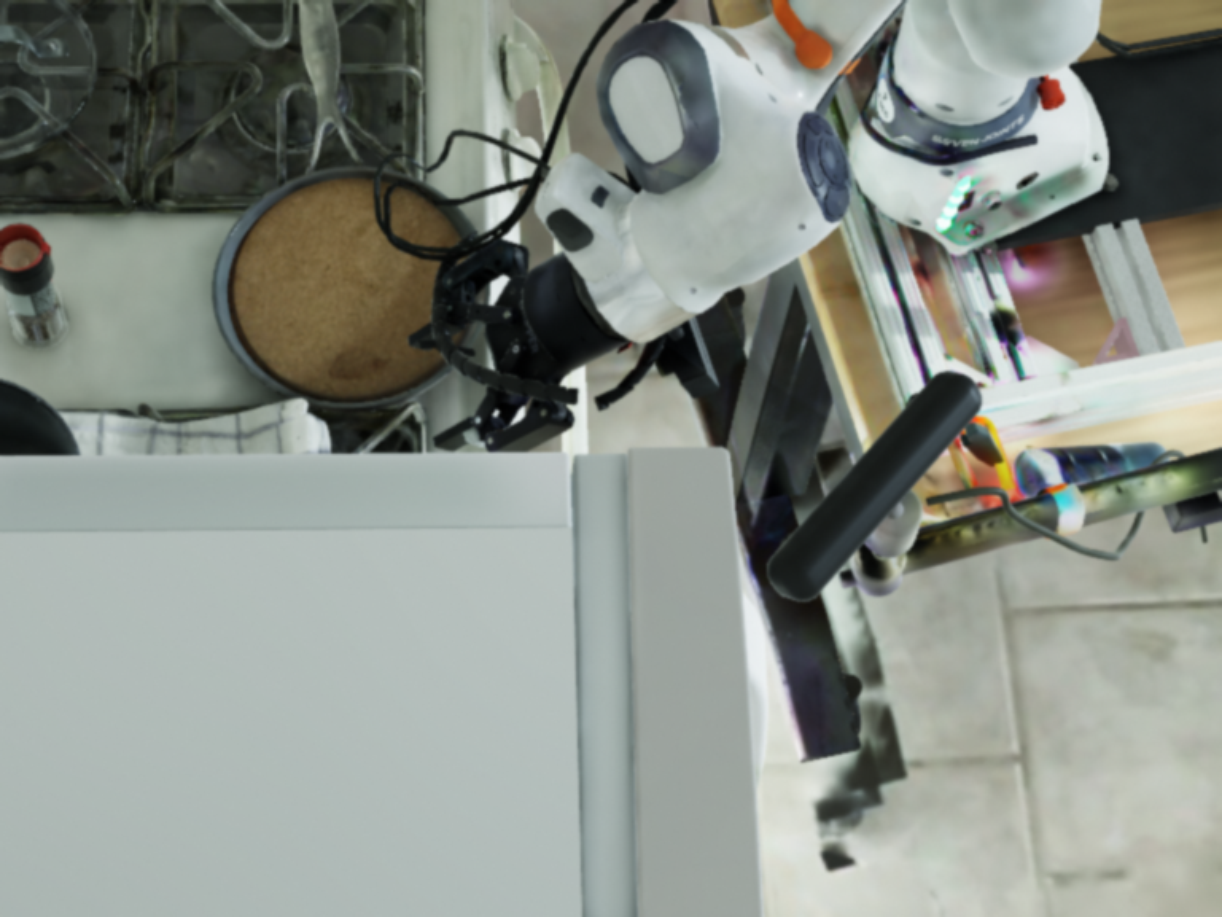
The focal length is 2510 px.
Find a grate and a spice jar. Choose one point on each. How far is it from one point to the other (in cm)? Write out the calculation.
Grate: pixel (186, 145), depth: about 192.0 cm
Spice jar: pixel (31, 274), depth: about 177.9 cm
Gap in the image plane: about 13.9 cm
Depth gap = 192.0 - 177.9 = 14.1 cm
Total distance = sqrt(gap in the image plane^2 + depth gap^2) = sqrt(13.9^2 + 14.1^2) = 19.8 cm
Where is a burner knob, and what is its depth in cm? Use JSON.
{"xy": [525, 62], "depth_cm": 207.0}
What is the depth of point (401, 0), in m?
2.030
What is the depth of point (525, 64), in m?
2.071
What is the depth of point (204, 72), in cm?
201.8
